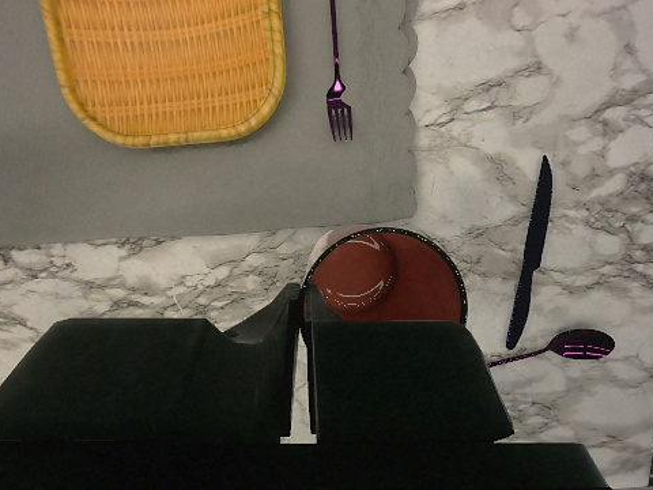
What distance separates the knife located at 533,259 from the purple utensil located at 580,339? Approximately 114 mm.
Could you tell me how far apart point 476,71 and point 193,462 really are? About 343 mm, straight-line.
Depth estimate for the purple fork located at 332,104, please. The depth is 253 mm.
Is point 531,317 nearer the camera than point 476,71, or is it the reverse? It looks like point 476,71 is nearer.
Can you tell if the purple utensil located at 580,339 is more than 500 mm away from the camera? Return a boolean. false
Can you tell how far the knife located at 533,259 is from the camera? It's 288 mm away.
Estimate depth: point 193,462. That's 22 mm.
